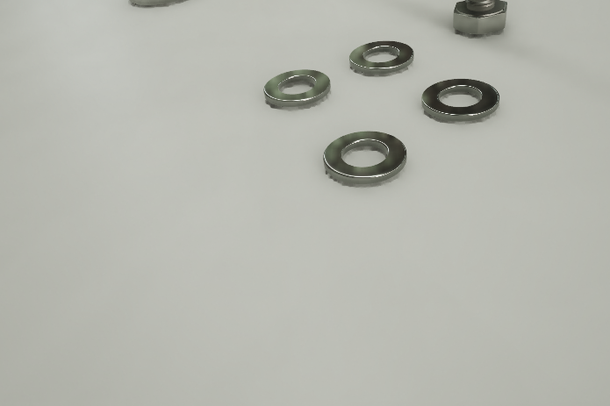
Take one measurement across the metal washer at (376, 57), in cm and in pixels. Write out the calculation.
True span ≈ 2.0 cm
Edges: (349, 57), (414, 57)
Span in pixels = 414 − 349 = 65 px
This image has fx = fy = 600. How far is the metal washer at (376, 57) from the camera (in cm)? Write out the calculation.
Distance from the camera = focal length × true span / span in pixels = 600 × 2.0 / 65 = 18.5 cm
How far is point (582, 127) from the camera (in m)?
0.143
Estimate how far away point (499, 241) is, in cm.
11.6
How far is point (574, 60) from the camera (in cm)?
17.0
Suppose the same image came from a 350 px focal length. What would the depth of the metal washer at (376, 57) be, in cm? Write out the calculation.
Distance from the camera = focal length × true span / span in pixels = 350 × 2.0 / 65 = 10.8 cm
